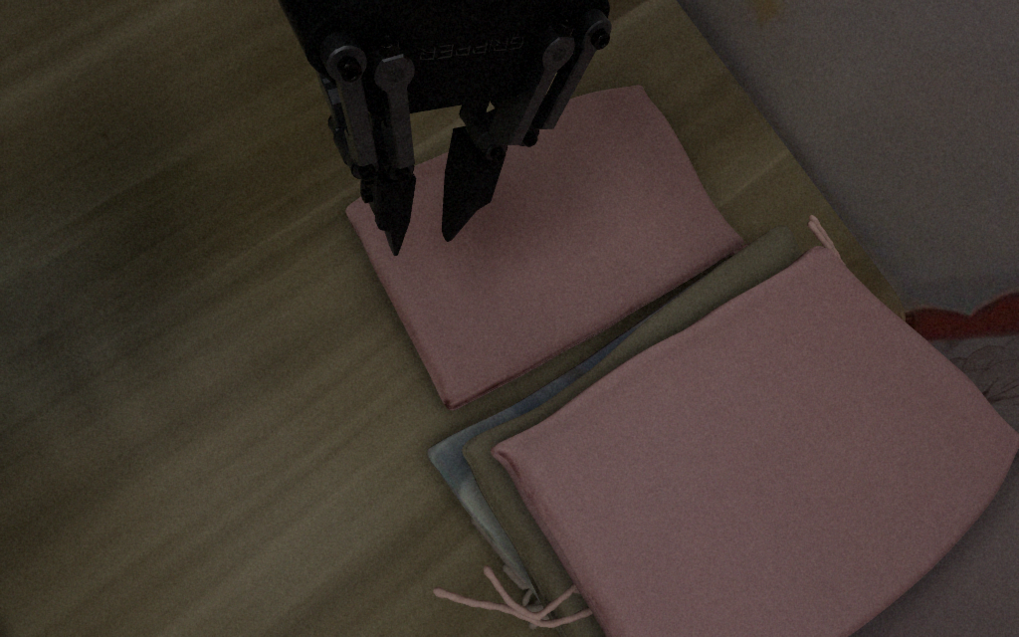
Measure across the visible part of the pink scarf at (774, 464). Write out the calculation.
True size ≈ 26.8 cm
Edge pixels: (552, 627), (935, 348)
Size in pixels = √((935 − 552)² + (627 − 348)²) = 474 px
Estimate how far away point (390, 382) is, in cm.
36.7
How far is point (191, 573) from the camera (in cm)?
32.9
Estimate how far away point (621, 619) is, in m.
0.249
